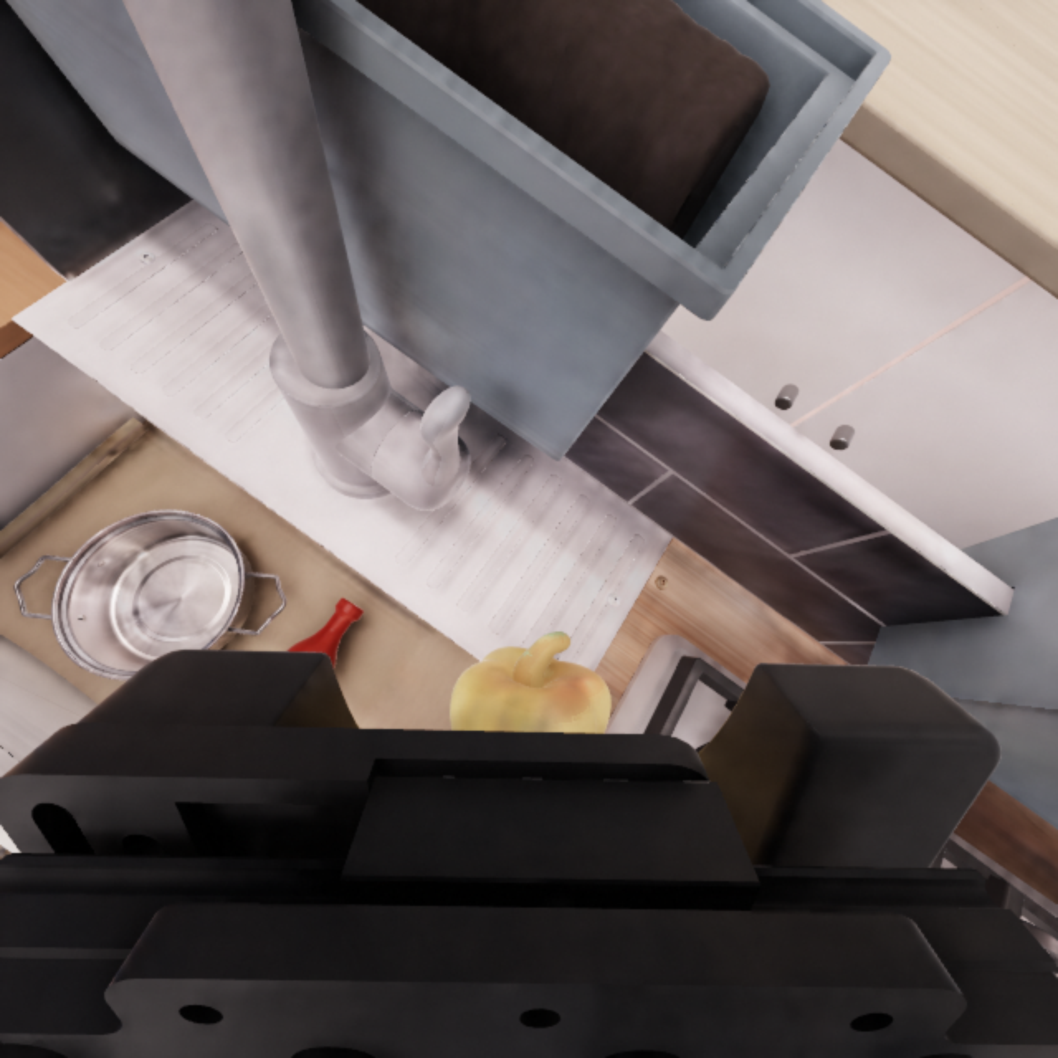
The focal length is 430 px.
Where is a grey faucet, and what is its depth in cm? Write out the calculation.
Pixel: (432, 475)
Edges: (401, 420), (469, 470)
Apparent span = √((469 - 401)² + (470 - 420)²) = 84 px
Actual span ≈ 3.2 cm
Depth = focal length · actual span / apparent span = 430 · 3.2 / 84 = 16.4 cm
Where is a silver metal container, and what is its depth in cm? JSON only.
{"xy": [141, 610], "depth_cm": 26.8}
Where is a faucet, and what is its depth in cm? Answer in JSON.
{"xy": [214, 58], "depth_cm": 6.6}
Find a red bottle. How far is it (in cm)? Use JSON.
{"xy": [347, 615], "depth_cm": 26.4}
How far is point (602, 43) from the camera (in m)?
0.10
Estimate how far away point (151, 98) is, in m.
0.14
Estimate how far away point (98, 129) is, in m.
0.19
